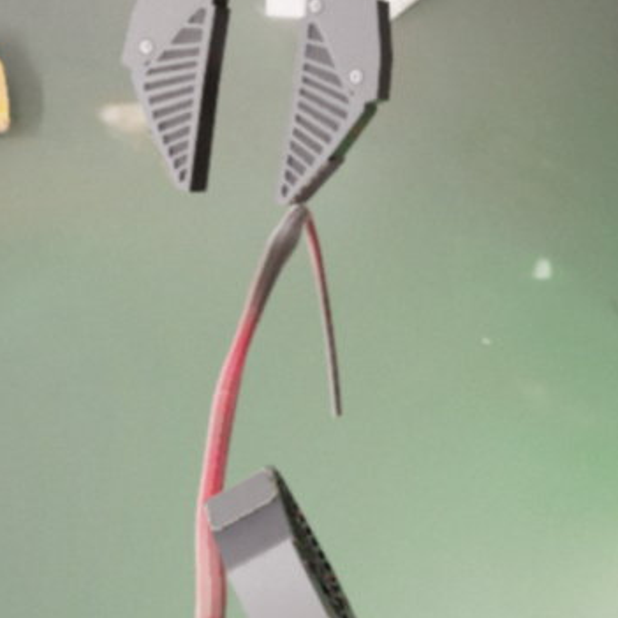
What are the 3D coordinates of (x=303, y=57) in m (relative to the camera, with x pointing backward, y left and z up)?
(-1.172, 0.002, 0.085)

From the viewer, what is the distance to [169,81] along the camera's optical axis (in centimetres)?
118.2

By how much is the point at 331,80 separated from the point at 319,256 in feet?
0.606

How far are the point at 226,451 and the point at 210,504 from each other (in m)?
0.022

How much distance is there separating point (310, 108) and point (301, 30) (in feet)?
0.087

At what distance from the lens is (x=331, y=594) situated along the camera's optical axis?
1177 millimetres

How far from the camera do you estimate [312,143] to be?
1.174 m

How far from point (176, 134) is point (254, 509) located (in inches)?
5.15

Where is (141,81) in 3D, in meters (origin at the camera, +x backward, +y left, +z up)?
(-1.183, 0.057, 0.078)

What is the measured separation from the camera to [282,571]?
3.775ft

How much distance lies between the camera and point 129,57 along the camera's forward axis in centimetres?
118.4

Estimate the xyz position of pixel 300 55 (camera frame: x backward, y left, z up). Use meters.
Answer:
(-1.173, 0.003, 0.086)

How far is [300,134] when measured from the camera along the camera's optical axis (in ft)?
3.853

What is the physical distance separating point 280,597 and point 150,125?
16.8cm

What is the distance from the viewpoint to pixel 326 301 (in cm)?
136.0

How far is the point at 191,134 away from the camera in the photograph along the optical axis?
3.871ft

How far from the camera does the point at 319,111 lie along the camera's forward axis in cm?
117.2

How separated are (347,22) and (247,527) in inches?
6.87
